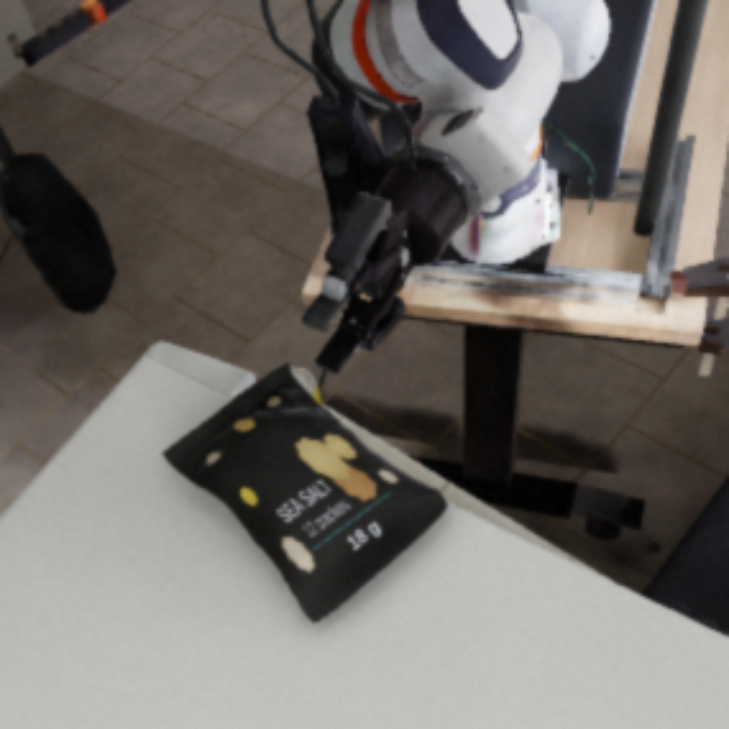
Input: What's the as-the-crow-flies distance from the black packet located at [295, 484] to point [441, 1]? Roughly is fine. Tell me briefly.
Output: roughly 39 centimetres
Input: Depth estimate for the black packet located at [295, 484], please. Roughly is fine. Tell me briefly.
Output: The depth is 61 centimetres.
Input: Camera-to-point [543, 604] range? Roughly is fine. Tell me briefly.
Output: Depth: 58 centimetres.
